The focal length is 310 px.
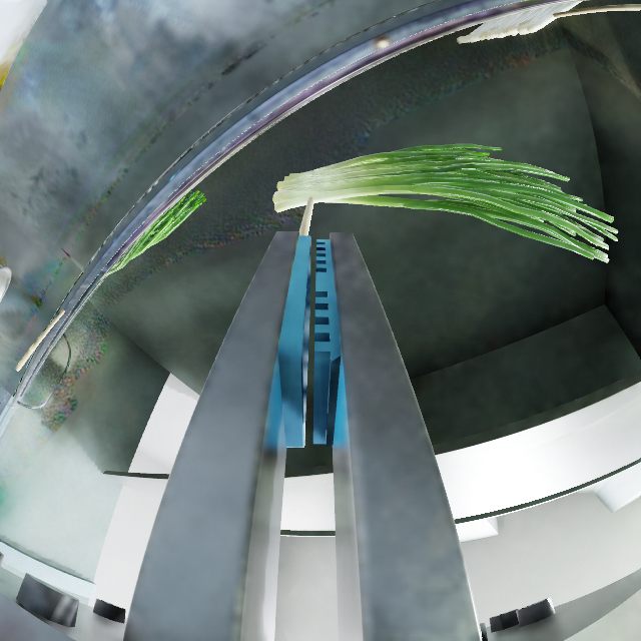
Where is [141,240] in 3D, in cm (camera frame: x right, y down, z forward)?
(-15.9, -7.1, 24.2)

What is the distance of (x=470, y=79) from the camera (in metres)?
0.428

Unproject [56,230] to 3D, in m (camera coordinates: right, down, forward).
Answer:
(-0.214, -0.073, 0.183)

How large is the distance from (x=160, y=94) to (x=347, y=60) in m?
0.103

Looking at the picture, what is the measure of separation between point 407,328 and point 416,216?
343mm

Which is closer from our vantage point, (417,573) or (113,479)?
(417,573)

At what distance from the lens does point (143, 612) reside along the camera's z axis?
0.038 feet

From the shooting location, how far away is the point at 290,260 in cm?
6.0

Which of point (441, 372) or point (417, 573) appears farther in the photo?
point (441, 372)

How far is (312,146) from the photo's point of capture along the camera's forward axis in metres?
0.569

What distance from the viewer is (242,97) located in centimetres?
12.9

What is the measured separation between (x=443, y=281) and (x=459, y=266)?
0.195 ft

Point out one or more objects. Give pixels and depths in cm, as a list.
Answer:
- green onion skewer [388,171]: 17.4 cm

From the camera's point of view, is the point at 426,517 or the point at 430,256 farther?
the point at 430,256

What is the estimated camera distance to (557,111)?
421 mm

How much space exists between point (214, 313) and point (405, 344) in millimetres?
586

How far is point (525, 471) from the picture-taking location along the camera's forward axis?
377 mm

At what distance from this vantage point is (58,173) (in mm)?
150
